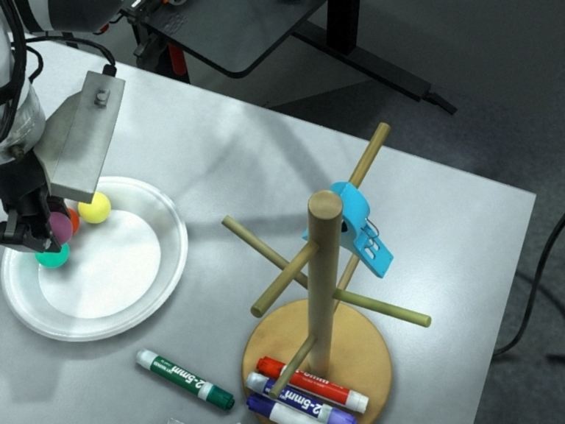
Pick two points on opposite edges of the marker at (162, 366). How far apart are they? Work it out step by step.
Physical size ~ 9.3 cm
Edges: (137, 353), (208, 392)
Size in pixels = sqrt((208 - 137)**2 + (392 - 353)**2) = 81 px
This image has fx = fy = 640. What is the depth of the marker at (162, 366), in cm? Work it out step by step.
Depth = focal length * physical size / size in pixels = 640 * 9.3 / 81 = 73.5 cm
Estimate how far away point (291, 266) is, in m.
0.42
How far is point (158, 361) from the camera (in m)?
0.71
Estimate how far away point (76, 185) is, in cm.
54.9
